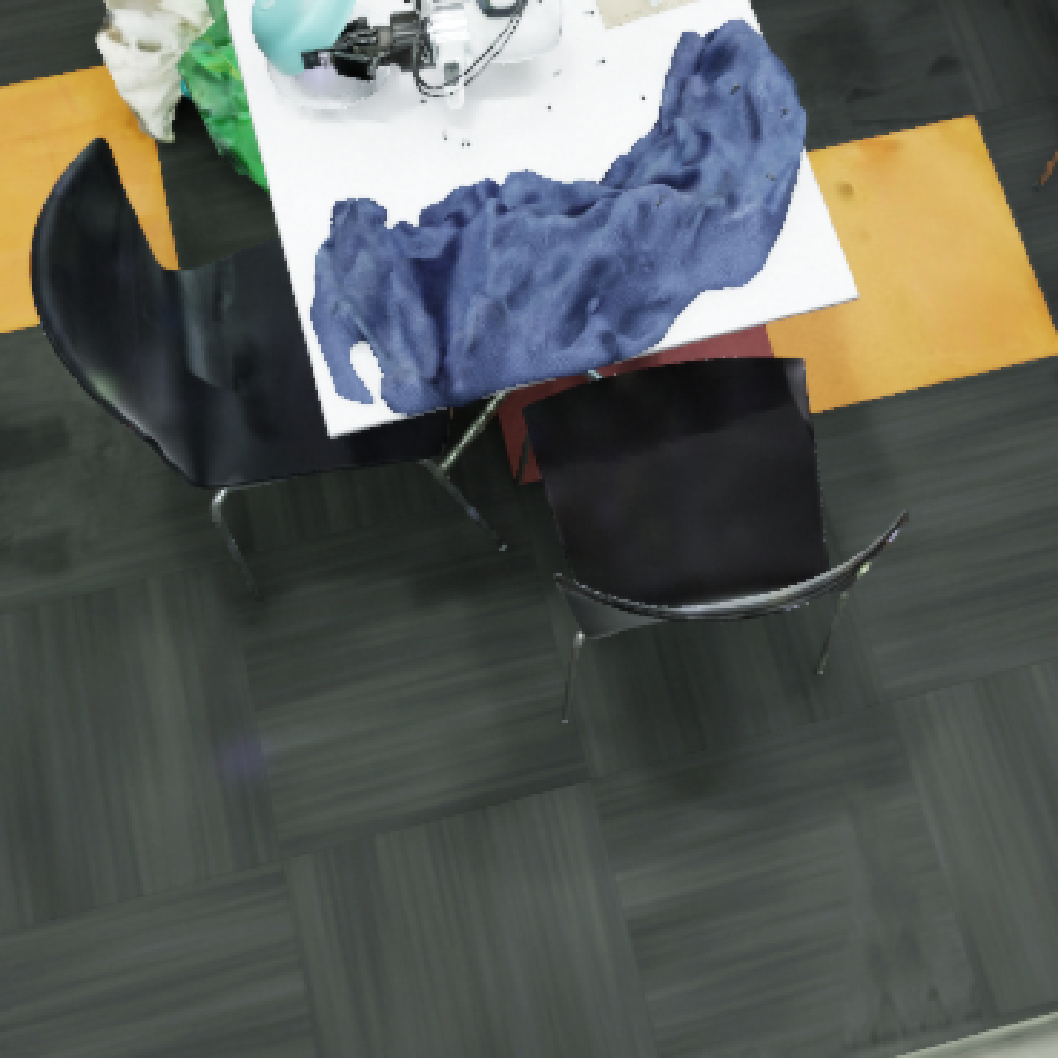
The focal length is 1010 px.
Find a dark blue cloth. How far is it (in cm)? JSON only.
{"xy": [709, 147], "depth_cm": 139.1}
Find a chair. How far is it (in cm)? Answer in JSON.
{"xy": [718, 523], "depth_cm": 164.6}
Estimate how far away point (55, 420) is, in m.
2.13
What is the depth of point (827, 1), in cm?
236.4
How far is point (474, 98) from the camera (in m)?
1.48
